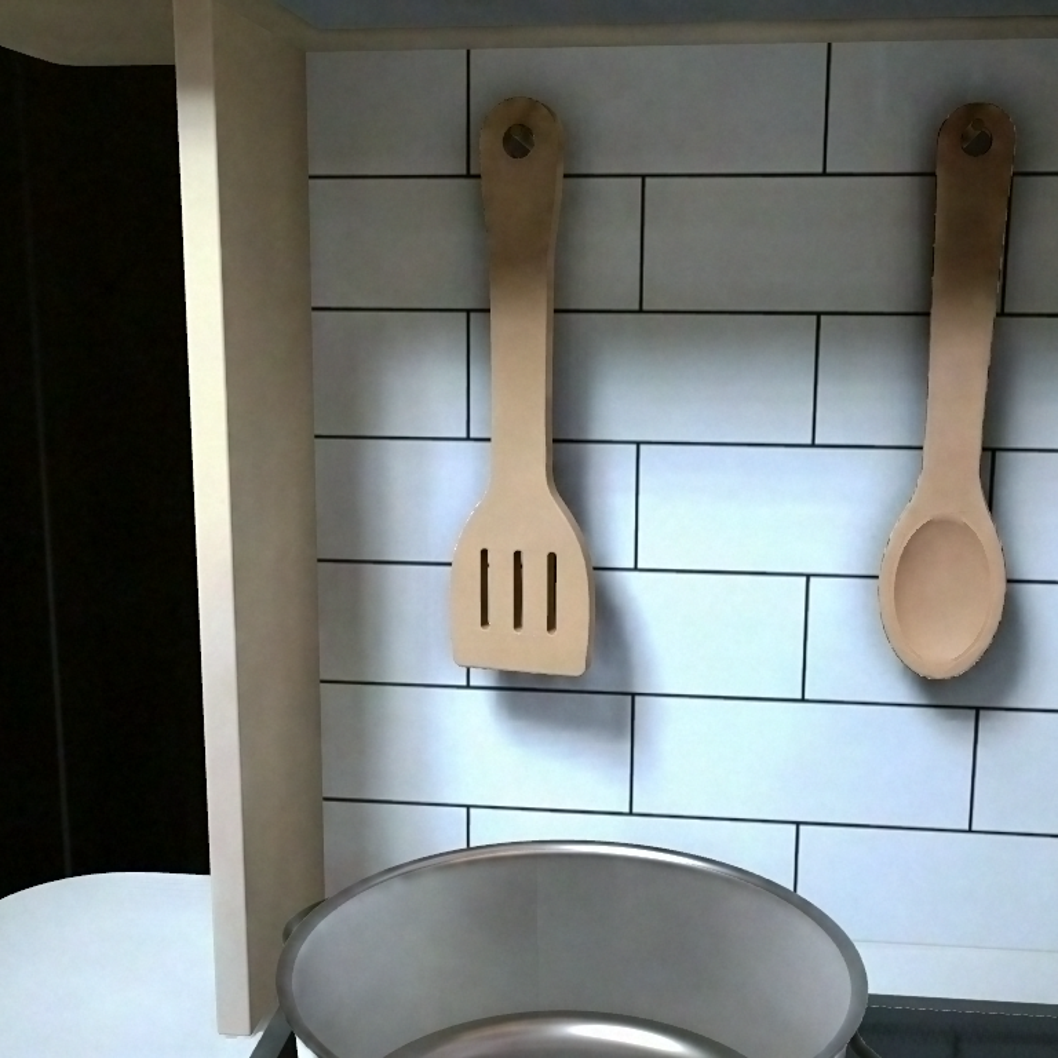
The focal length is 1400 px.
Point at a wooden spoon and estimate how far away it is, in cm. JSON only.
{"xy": [953, 579], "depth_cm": 37.9}
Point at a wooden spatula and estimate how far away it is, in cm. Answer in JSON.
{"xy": [520, 449], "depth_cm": 37.7}
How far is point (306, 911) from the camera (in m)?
0.337
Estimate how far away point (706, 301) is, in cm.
39.1
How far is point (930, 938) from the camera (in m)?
0.413
